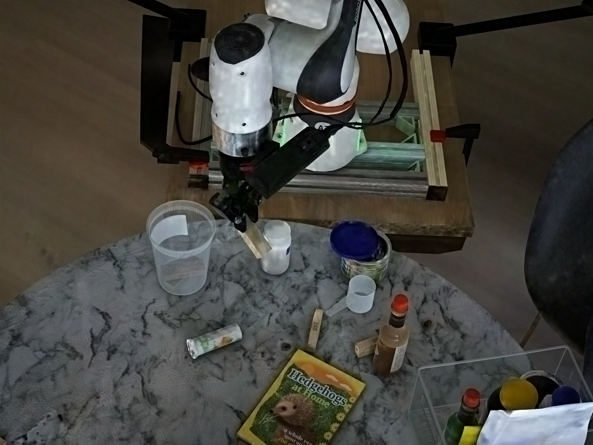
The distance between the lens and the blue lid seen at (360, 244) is 1.85 m.
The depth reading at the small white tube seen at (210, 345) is 1.73 m.
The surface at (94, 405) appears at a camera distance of 1.67 m.
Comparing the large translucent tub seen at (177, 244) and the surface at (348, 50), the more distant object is the large translucent tub seen at (177, 244).
